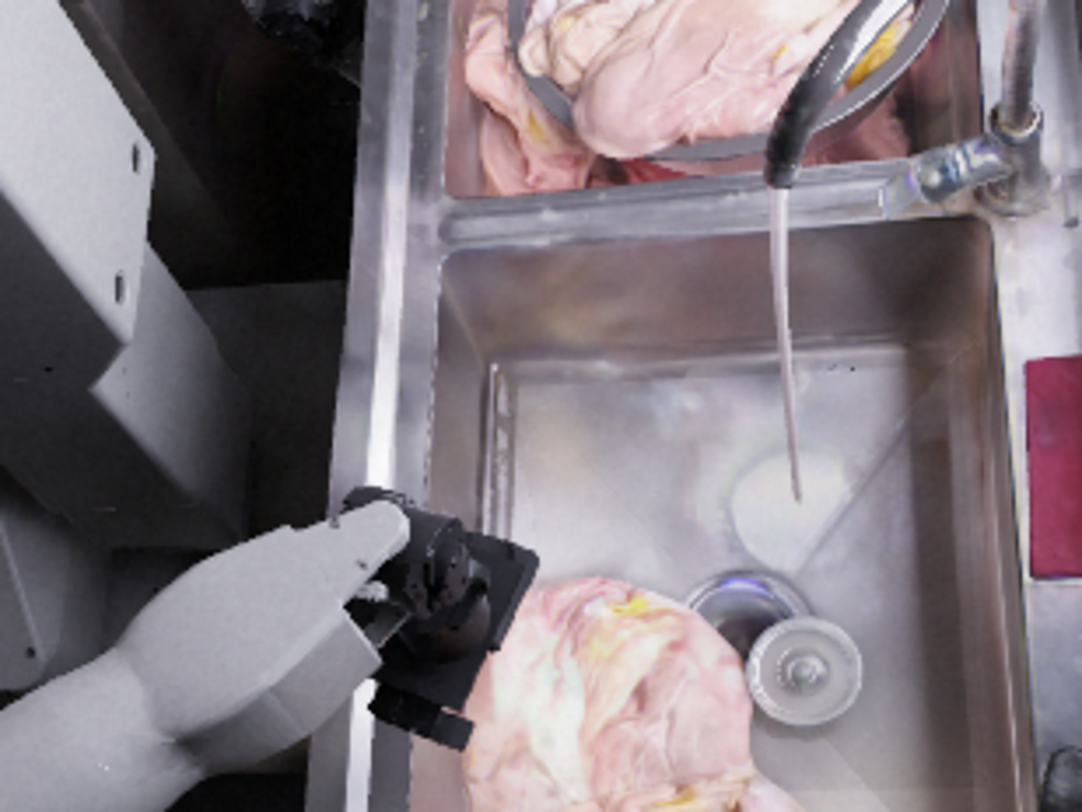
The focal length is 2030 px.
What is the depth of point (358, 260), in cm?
157.7
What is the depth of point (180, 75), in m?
2.10
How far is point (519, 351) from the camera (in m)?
1.71
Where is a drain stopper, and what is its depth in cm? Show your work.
Location: (789, 680)
Edge pixels: (763, 630), (843, 710)
Size in the image = sqrt((843 - 763)**2 + (710 - 630)**2) = 113 px
Actual size ~ 8.5 cm
Depth = focal length * actual size / size in the image = 2030 * 8.5 / 113 = 152.7 cm
